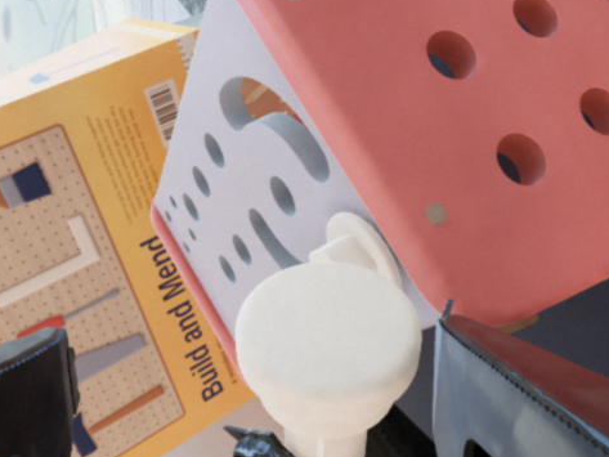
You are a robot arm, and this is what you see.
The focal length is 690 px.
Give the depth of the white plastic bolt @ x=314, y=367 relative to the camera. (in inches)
Approx. 3.6 inches

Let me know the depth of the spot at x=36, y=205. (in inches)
Approx. 22.1 inches

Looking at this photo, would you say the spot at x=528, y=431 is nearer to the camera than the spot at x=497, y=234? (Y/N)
Y

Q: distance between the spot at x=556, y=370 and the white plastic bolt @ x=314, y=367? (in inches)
Approx. 1.4 inches

